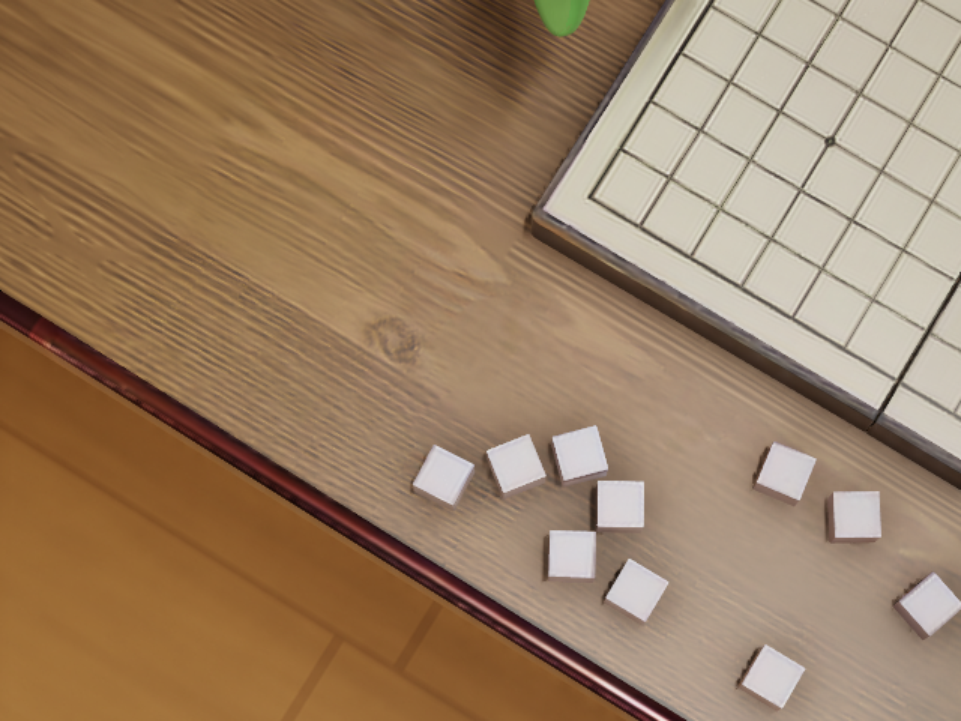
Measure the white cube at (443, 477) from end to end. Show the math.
Actual span ≈ 1.2 cm
Edges: (432, 499), (455, 455)
Span in pixels = √((455 - 432)² + (499 - 455)²) = 50 px
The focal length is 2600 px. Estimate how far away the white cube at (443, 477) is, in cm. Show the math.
Depth = focal length · actual span / span in pixels = 2600 · 1.2 / 50 = 62.4 cm
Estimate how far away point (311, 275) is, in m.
0.626
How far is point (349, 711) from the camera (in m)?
1.350
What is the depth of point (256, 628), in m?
1.359
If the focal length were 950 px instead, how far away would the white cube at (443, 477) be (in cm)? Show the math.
Depth = focal length · actual span / span in pixels = 950 · 1.2 / 50 = 22.8 cm
